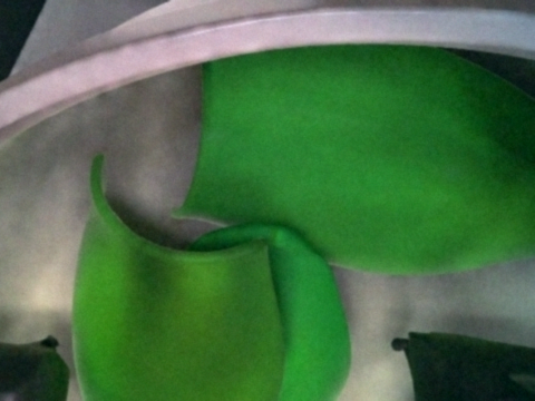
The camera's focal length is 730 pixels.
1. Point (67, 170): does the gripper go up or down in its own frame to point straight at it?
up
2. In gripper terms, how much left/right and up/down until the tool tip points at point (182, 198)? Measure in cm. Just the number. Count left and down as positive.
+0.7, -1.8
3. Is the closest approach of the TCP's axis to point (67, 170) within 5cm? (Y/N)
Y
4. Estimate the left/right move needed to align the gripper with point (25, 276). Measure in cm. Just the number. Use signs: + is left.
+3.2
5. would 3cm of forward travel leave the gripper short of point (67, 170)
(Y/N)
N
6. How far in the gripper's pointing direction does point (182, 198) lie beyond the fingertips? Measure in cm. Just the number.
1.0
